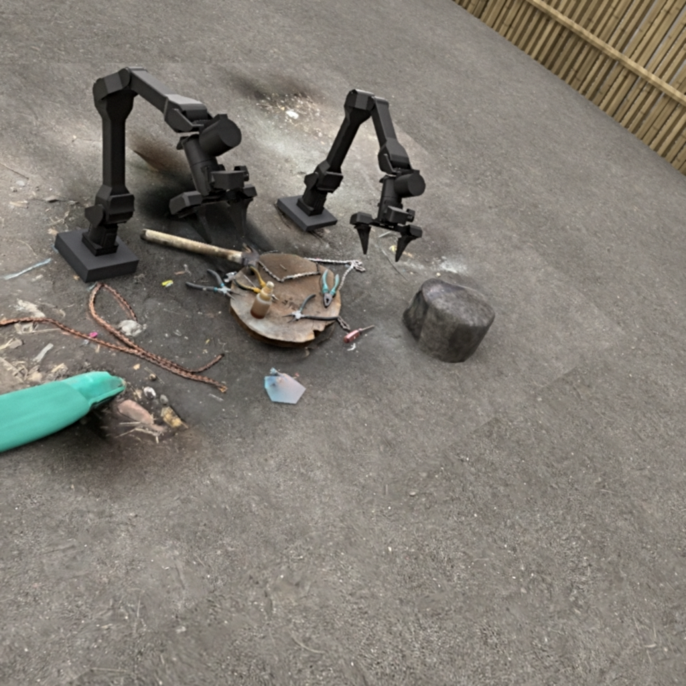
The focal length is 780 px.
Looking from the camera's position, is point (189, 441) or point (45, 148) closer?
point (189, 441)

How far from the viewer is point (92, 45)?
263.8 centimetres

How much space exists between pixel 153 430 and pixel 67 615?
0.439m

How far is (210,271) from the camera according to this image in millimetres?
2019

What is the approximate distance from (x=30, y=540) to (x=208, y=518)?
328mm

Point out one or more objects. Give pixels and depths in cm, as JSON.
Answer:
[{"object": "dark stump", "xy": [444, 315], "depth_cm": 212.9}, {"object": "plastic scrap", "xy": [282, 393], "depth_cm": 182.1}, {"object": "brownish bottle", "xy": [260, 313], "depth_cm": 189.5}]

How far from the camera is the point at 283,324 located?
193.4 centimetres

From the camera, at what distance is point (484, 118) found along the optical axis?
369.6 centimetres

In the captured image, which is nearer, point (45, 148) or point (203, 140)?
point (203, 140)

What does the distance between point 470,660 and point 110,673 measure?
27.53 inches

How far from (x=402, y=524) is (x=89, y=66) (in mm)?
1799

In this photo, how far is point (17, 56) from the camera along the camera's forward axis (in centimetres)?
239.8

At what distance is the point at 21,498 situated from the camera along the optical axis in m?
1.403

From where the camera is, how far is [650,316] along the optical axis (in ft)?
9.732

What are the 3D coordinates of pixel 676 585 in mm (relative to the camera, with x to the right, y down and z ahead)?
(832, 605, 1943)

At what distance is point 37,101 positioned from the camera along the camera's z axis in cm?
226.4

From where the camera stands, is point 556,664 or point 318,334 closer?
point 556,664

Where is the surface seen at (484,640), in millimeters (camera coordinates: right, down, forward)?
(288, 608, 1594)
